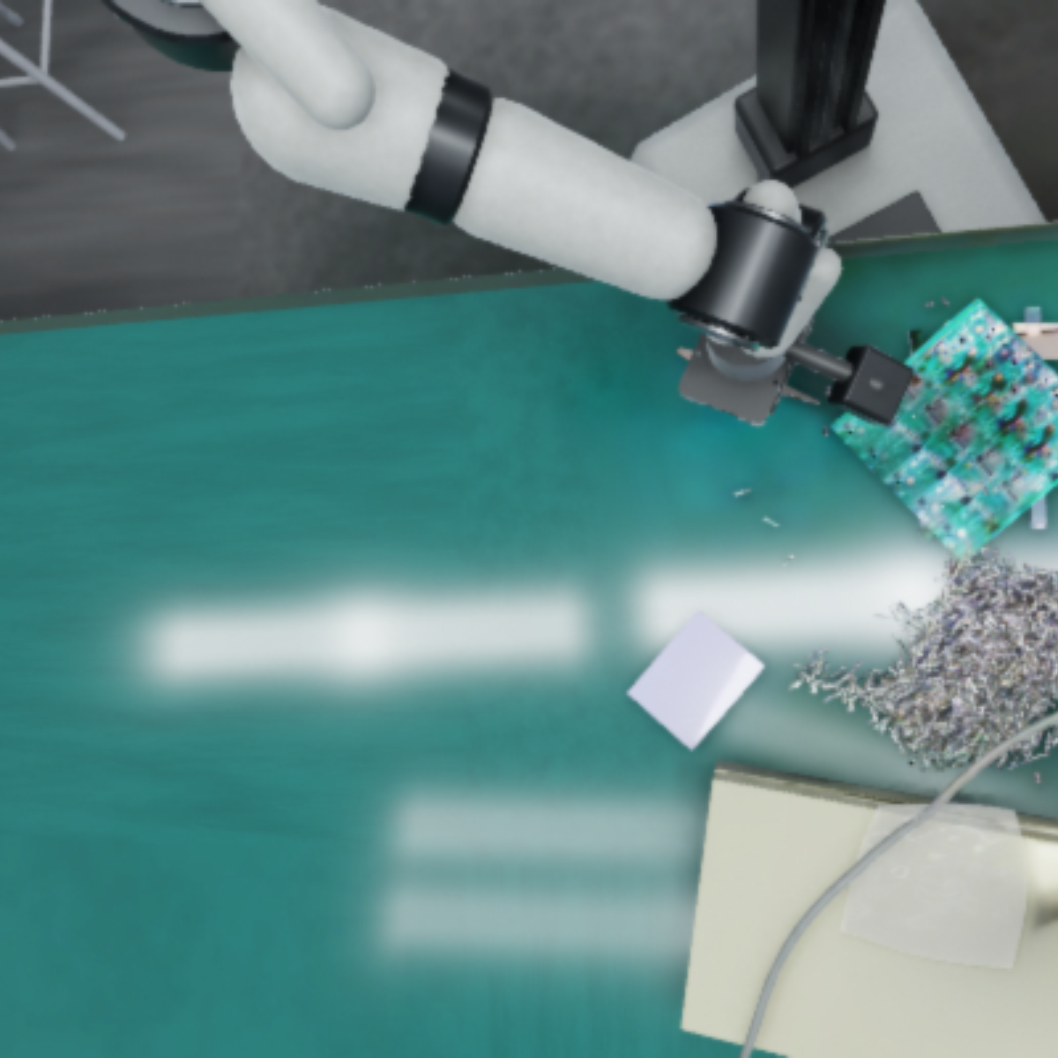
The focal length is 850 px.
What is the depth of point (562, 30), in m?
1.541
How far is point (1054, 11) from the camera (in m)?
1.365
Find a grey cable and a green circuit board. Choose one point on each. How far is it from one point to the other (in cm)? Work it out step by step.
Grey cable: pixel (845, 882), depth ≈ 58.5 cm
Green circuit board: pixel (942, 416), depth ≈ 66.4 cm
Difference in the image plane ≈ 34.8 cm
Depth difference = 66.4 - 58.5 = 7.9 cm
Distance = √(difference in the image plane² + depth difference²) = √(34.8² + 7.9²) = 35.7 cm
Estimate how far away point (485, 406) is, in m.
0.751
